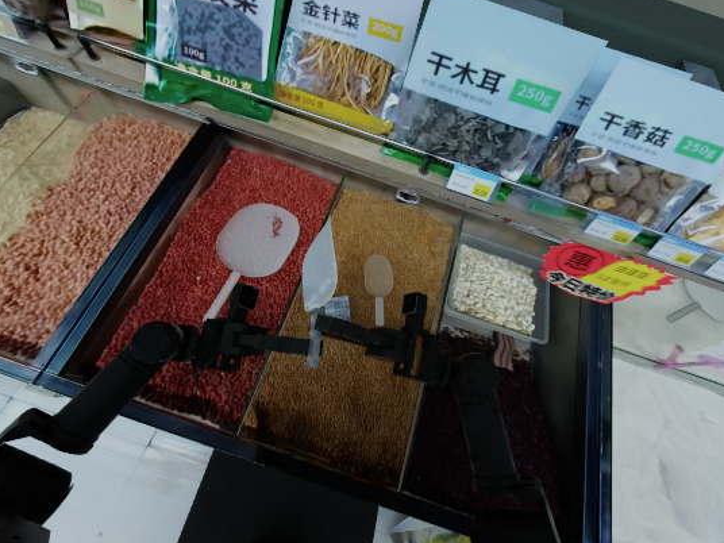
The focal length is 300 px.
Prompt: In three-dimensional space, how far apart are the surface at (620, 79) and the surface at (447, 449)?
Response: ~77.7 cm

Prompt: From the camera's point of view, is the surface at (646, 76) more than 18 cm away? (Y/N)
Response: Y.

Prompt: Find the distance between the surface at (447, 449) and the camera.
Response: About 74.4 cm.

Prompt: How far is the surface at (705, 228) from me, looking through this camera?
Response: Estimated at 46.4 cm.

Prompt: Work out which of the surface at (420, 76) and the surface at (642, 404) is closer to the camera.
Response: The nearer one is the surface at (420, 76).

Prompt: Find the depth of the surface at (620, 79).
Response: It's 38.2 cm away.

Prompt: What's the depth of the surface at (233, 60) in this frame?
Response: Maybe 45.4 cm.

